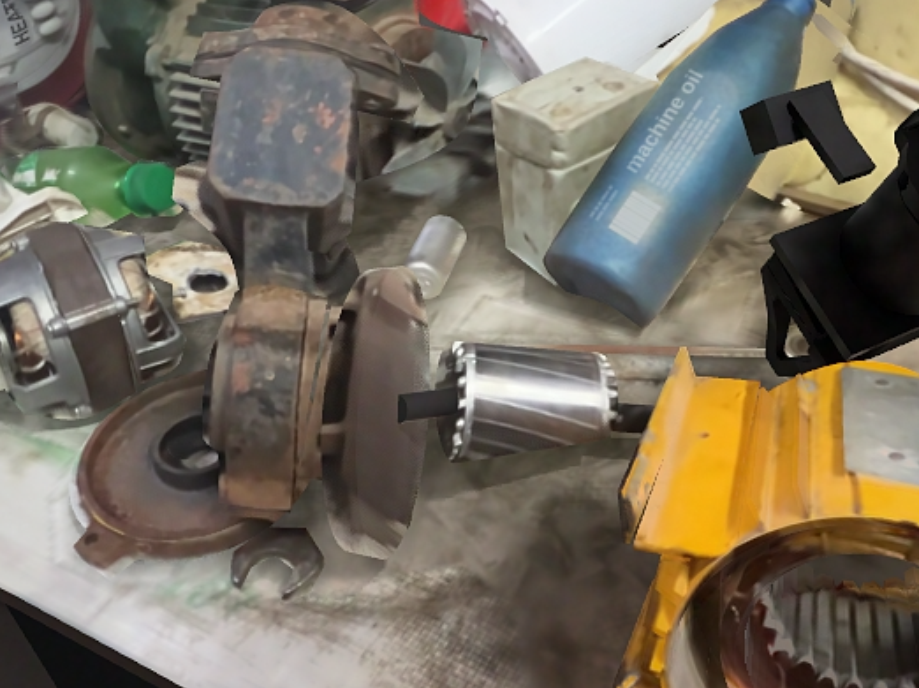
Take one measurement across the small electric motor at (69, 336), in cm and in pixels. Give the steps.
Actual span ≈ 10.9 cm
Opposite edges: (69, 221), (69, 418)
Apparent span = 418 − 221 = 197 px
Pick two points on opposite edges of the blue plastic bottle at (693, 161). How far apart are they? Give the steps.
Actual span ≈ 8.0 cm
Opposite edges: (634, 121), (741, 193)
Apparent span = √((741 − 634)² + (193 − 121)²) = 129 px
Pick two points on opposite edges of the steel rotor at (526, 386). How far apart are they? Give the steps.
Actual span ≈ 5.1 cm
Opposite edges: (526, 347), (526, 452)
Apparent span = 452 − 347 = 105 px
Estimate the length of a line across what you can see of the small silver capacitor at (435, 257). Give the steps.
Actual span ≈ 2.9 cm
Opposite edges: (413, 246), (454, 266)
Apparent span = √((454 − 413)² + (266 − 246)²) = 46 px
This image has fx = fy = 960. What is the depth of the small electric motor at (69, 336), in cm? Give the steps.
Distance from the camera = focal length × actual span / apparent span = 960 × 10.9 / 197 = 53.1 cm
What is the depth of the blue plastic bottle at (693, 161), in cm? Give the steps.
Distance from the camera = focal length × actual span / apparent span = 960 × 8.0 / 129 = 59.5 cm
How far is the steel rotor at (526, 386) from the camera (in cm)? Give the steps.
Distance from the camera = focal length × actual span / apparent span = 960 × 5.1 / 105 = 46.6 cm
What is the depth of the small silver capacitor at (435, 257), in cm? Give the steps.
Distance from the camera = focal length × actual span / apparent span = 960 × 2.9 / 46 = 60.5 cm
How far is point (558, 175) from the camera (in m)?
0.579
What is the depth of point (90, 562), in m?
0.467
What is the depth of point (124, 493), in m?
0.497
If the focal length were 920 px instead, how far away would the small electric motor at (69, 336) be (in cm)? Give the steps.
Distance from the camera = focal length × actual span / apparent span = 920 × 10.9 / 197 = 50.9 cm
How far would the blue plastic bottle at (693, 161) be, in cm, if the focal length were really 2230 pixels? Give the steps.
Distance from the camera = focal length × actual span / apparent span = 2230 × 8.0 / 129 = 138.3 cm
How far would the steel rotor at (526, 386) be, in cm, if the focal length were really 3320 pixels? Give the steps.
Distance from the camera = focal length × actual span / apparent span = 3320 × 5.1 / 105 = 161.3 cm
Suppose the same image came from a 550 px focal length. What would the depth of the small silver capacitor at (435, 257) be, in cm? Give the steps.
Distance from the camera = focal length × actual span / apparent span = 550 × 2.9 / 46 = 34.7 cm
